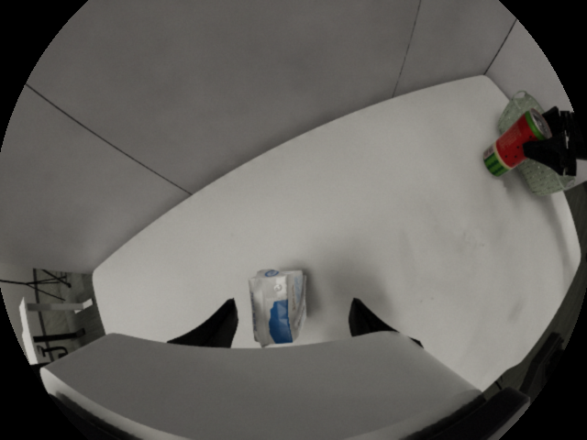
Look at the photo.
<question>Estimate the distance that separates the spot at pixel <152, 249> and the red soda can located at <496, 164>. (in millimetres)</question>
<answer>623 mm</answer>
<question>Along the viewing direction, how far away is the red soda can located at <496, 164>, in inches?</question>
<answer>8.7 in</answer>
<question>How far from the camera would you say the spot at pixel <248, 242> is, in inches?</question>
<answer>11.4 in</answer>
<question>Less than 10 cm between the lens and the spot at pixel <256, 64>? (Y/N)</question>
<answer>N</answer>
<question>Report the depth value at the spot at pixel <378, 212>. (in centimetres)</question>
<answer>27.0 cm</answer>
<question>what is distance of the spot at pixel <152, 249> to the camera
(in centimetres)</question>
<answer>31.4 cm</answer>
